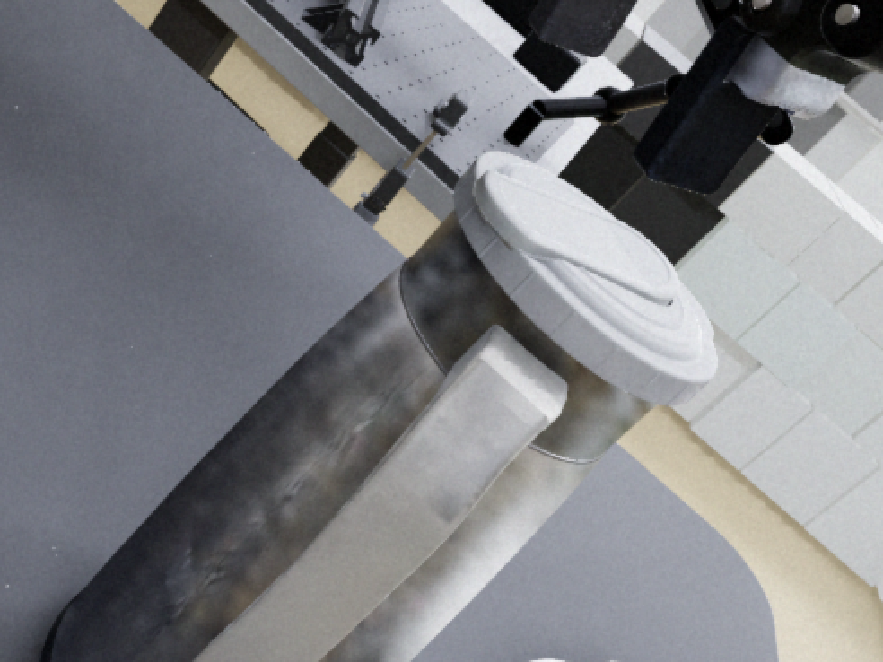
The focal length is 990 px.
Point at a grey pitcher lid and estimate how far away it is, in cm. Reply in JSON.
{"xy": [603, 322], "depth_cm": 24.0}
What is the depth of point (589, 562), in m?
0.608
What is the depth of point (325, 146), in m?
1.887
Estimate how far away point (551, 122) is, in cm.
115.9
